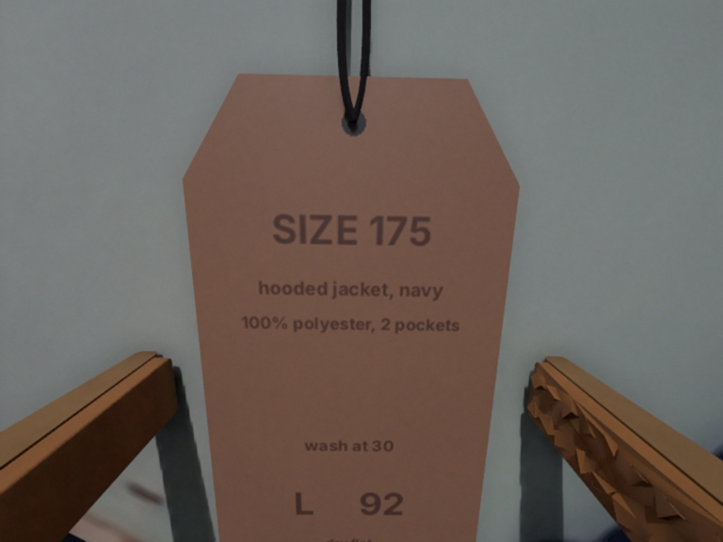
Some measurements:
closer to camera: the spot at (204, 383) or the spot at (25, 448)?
The spot at (25, 448).
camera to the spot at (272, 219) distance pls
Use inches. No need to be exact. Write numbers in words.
Two inches.
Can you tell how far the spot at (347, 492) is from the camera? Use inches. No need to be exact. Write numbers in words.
Three inches.
